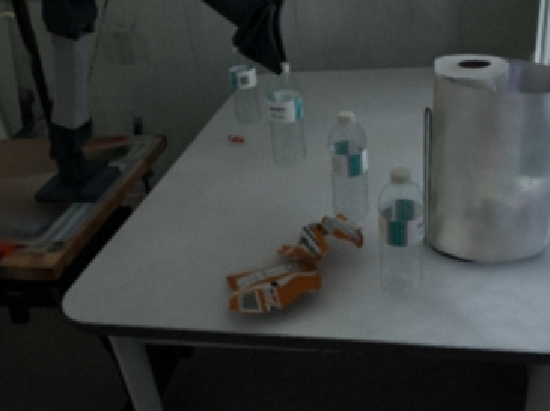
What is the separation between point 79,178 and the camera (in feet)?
4.56

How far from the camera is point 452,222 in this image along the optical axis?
36.80 inches

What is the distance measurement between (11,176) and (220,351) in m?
0.86

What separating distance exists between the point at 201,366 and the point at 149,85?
112.1cm

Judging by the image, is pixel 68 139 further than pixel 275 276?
Yes

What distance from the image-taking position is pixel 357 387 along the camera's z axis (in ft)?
5.89

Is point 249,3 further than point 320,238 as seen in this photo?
Yes

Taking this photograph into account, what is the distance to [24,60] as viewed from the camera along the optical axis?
1.84m

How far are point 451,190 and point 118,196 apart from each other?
2.571 ft

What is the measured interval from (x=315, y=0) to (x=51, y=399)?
155.6 cm

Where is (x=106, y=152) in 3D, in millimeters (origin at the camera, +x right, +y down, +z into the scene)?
(-428, -132, 1605)

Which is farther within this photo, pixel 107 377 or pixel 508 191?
pixel 107 377

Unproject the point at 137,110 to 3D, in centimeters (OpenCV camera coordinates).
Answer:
(-54.2, -37.3, 251.5)

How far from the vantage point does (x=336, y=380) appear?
1834 mm

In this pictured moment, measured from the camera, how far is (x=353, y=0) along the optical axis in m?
2.12

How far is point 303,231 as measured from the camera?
970mm

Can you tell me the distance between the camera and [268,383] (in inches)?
73.11
